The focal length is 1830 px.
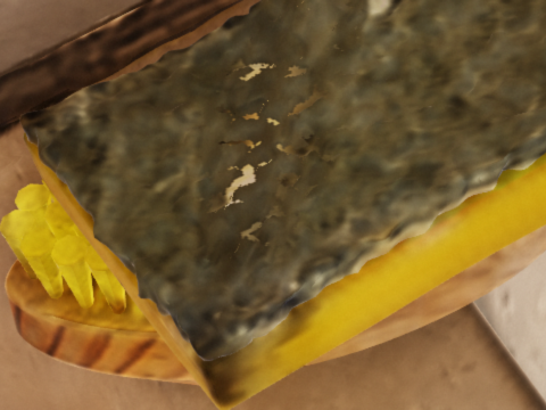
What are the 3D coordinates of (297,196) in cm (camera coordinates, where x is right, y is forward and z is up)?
(0.5, 33.7, 0.2)

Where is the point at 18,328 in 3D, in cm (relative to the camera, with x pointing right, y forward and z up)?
(-5.5, 39.4, -2.7)

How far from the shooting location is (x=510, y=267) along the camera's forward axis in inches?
15.55

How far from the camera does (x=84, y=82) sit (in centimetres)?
42.0

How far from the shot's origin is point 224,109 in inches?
14.21

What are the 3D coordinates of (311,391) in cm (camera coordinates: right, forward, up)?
(0.9, 41.1, -4.2)

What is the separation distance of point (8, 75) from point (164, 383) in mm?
79

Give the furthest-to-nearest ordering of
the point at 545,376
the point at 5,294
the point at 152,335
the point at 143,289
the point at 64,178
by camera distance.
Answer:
the point at 545,376 > the point at 5,294 > the point at 152,335 > the point at 64,178 > the point at 143,289

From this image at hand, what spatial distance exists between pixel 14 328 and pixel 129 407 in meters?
0.03

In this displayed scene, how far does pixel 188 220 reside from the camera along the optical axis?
0.34m

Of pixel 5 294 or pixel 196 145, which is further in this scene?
pixel 5 294

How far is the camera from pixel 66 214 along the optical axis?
1.229 feet

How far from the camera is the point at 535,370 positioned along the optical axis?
632 millimetres

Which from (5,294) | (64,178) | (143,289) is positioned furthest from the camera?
(5,294)

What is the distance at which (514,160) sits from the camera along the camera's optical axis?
0.34 meters

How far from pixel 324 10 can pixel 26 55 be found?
0.08m

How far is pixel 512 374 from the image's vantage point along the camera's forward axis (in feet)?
1.36

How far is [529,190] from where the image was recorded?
1.107 ft

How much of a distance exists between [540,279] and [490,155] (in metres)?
0.28

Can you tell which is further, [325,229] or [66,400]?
[66,400]

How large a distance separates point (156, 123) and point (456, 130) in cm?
6.0

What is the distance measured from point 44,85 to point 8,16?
2.5 centimetres

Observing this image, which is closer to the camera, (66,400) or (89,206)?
(89,206)
